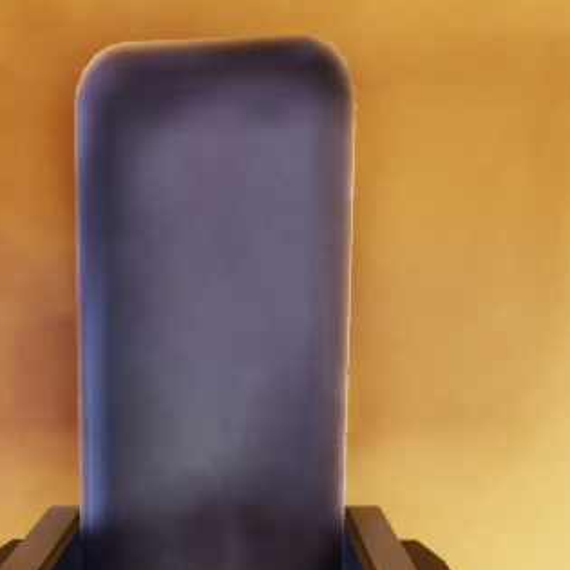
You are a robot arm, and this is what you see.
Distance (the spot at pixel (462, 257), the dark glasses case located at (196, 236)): 0.07 m
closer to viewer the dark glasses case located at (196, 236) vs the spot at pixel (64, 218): the dark glasses case located at (196, 236)
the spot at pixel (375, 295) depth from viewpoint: 0.10 m
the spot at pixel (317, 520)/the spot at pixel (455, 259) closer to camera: the spot at pixel (317, 520)
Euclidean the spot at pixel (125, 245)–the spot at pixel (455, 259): 0.07 m
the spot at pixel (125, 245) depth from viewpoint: 0.06 m
